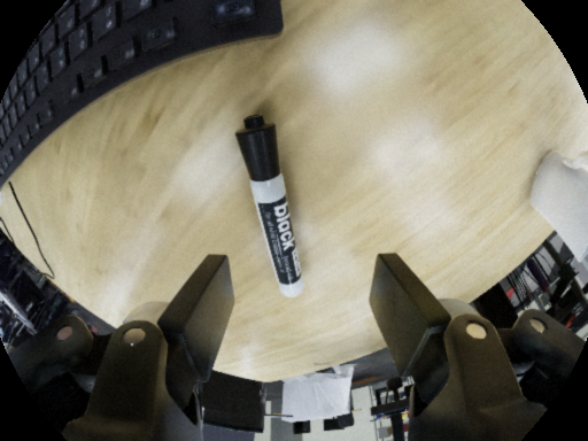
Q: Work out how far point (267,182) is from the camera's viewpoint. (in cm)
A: That's 9.7 centimeters.
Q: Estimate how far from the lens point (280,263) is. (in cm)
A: It's 12.9 centimeters away.
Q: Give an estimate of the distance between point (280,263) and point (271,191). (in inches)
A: They're about 1.9 inches apart.
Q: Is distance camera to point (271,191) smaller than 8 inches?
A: Yes.
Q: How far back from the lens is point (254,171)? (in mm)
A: I'd estimate 94 millimeters.
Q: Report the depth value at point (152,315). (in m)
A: About 0.041 meters from the camera.
